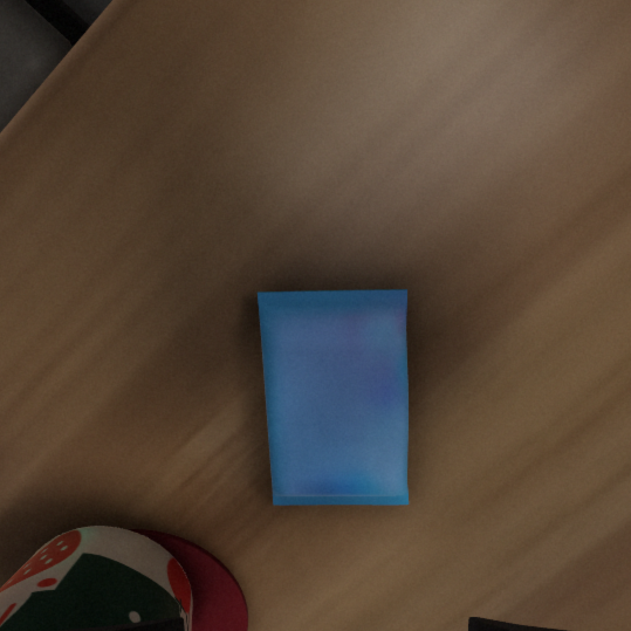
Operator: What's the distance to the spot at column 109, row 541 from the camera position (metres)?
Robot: The depth of the spot at column 109, row 541 is 0.299 metres.
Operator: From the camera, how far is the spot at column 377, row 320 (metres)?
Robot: The spot at column 377, row 320 sits 0.256 metres from the camera.
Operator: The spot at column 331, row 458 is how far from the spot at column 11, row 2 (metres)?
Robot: As the crow flies, the spot at column 11, row 2 to the spot at column 331, row 458 is 0.683 metres.
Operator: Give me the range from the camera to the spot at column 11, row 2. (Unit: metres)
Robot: The depth of the spot at column 11, row 2 is 0.759 metres.
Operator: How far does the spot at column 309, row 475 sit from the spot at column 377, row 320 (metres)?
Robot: The straight-line distance between the spot at column 377, row 320 and the spot at column 309, row 475 is 0.065 metres.
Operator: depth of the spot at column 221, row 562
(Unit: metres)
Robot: The range from the camera to the spot at column 221, row 562 is 0.319 metres.
